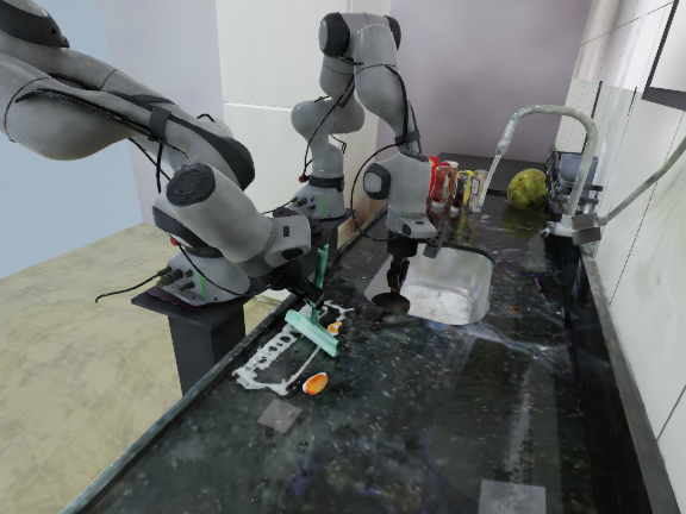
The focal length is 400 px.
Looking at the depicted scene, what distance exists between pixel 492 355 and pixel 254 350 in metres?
0.467

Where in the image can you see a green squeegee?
[334,349]

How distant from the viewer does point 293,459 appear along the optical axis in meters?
0.560

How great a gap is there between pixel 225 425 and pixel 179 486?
0.346ft

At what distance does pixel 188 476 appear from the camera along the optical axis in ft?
1.740

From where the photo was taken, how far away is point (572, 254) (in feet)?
3.340

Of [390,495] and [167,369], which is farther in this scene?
[167,369]

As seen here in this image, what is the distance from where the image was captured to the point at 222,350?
981mm

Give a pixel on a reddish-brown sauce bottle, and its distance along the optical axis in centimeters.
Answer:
[442, 193], 155.3 centimeters

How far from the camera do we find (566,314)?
0.924 meters

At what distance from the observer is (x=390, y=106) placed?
95.4cm

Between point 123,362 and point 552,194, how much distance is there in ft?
7.087

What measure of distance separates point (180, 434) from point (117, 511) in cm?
12.0

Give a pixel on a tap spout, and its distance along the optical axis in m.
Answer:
[571,210], 0.888 m

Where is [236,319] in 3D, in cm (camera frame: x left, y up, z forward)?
(27.6, -16.1, 101.2)

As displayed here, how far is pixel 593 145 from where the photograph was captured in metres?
0.826

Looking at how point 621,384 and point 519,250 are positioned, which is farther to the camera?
point 519,250

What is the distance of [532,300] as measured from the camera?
0.976 m

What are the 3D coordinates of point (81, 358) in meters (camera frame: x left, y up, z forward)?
(1.426, -0.554, 2.121)

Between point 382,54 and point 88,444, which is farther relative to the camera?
point 88,444
